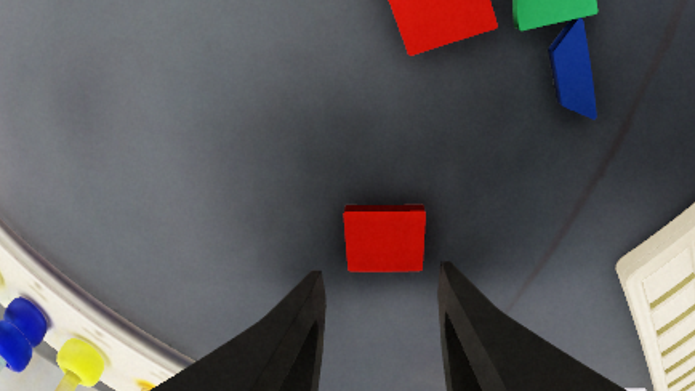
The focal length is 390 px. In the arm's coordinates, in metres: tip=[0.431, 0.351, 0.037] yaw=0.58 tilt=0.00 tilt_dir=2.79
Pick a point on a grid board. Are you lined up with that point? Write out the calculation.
Grid board: at (660, 292)
Where the gripper would land: (381, 253)
Error right in the image ≈ 0.122 m
Error up in the image ≈ -0.033 m
Image right, in the arm's axes = (cos(yaw), sin(yaw)) = (cos(0.58), sin(0.58)) = (0.836, 0.548)
Image up, in the arm's axes = (-sin(yaw), cos(yaw)) = (-0.548, 0.836)
Move = error right · image right + error up · image up = 0.122 · (0.836, 0.548) + (-0.033) · (-0.548, 0.836) = (0.120, 0.039) m
New position = tip + move = (0.431, 0.351) + (0.120, 0.039) = (0.551, 0.390) m
Length of the move = √(0.120² + 0.039²) = 0.126 m
Lined up (within 0.02 m)? 0.126 ≥ 0.02, so no
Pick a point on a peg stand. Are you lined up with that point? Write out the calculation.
Peg stand: at (80, 311)
Where the gripper would land: (381, 253)
Error right in the image ≈ -0.146 m
Error up in the image ≈ -0.042 m
Image right, in the arm's axes = (cos(yaw), sin(yaw)) = (cos(0.58), sin(0.58)) = (0.836, 0.548)
Image up, in the arm's axes = (-sin(yaw), cos(yaw)) = (-0.548, 0.836)
Move = error right · image right + error up · image up = -0.146 · (0.836, 0.548) + (-0.042) · (-0.548, 0.836) = (-0.099, -0.115) m
New position = tip + move = (0.431, 0.351) + (-0.099, -0.115) = (0.332, 0.236) m
Length of the move = √((-0.099)² + (-0.115)²) = 0.152 m
Lined up (within 0.02 m)? 0.152 ≥ 0.02, so no
